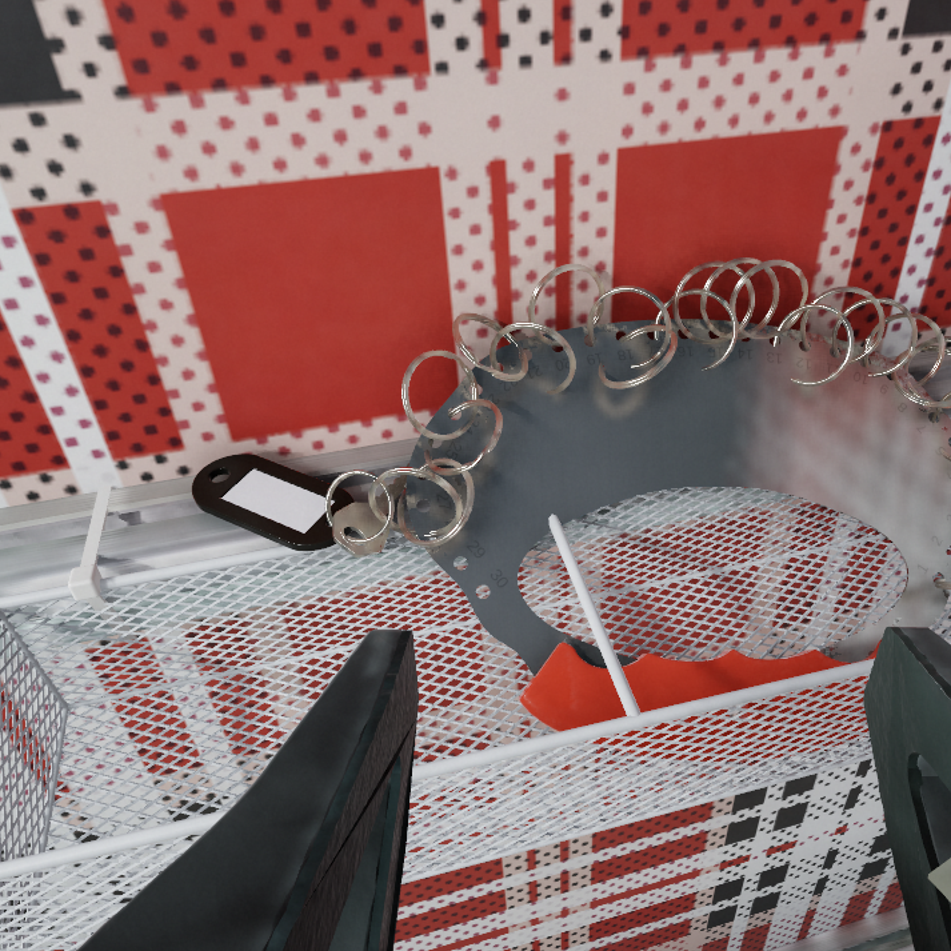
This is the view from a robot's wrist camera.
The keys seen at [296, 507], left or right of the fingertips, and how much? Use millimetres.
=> left 80 millimetres
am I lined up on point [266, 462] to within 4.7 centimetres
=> no
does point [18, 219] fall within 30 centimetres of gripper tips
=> yes
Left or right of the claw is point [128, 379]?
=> left
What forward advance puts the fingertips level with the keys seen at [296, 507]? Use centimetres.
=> 10.3 centimetres
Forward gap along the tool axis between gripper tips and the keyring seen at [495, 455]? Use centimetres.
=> 11.7 centimetres
